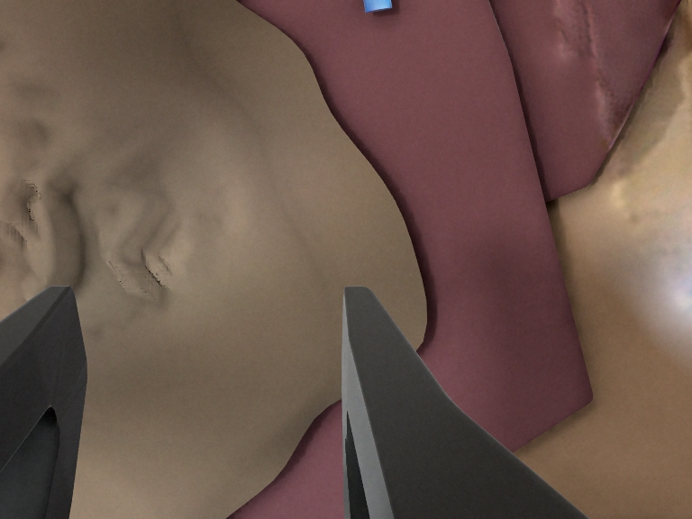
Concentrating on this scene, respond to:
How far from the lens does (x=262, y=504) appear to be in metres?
0.302

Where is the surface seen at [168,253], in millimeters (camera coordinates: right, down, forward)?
(-44, -1, 246)

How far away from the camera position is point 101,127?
24.0cm

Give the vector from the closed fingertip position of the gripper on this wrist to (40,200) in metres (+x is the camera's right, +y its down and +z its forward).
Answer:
(-0.056, -0.022, 0.113)

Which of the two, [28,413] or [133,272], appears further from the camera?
[133,272]

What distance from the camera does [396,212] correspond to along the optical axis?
0.277 meters

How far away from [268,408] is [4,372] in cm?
17.7

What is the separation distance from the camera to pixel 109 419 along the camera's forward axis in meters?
0.255

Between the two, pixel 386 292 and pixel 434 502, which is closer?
pixel 434 502

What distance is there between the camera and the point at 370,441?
0.082 metres

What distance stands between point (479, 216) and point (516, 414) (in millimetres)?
61

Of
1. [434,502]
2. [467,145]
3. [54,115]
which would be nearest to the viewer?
[434,502]

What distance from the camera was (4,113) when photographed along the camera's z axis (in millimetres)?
236

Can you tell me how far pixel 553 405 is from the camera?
0.300 m

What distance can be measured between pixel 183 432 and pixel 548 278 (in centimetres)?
11.3

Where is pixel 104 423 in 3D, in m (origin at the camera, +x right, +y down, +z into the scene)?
(-0.062, 0.042, 0.255)

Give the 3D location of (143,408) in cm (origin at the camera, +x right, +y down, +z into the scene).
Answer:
(-5.2, 3.8, 25.5)

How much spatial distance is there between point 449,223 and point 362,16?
0.062 metres

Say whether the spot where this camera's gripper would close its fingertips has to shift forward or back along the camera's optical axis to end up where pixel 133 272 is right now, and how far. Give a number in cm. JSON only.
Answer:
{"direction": "forward", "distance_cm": 12.6}

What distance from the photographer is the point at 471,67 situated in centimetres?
27.9

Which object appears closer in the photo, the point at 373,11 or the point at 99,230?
the point at 99,230

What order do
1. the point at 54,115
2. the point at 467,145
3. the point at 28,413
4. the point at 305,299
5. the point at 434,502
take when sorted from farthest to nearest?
the point at 467,145 > the point at 305,299 > the point at 54,115 > the point at 28,413 > the point at 434,502

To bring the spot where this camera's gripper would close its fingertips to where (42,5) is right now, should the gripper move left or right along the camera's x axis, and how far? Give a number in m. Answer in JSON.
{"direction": "left", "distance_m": 0.055}

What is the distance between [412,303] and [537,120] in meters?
0.065

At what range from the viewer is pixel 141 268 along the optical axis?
25.0 centimetres

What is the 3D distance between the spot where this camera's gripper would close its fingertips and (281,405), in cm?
15.0

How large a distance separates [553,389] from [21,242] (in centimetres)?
15.7
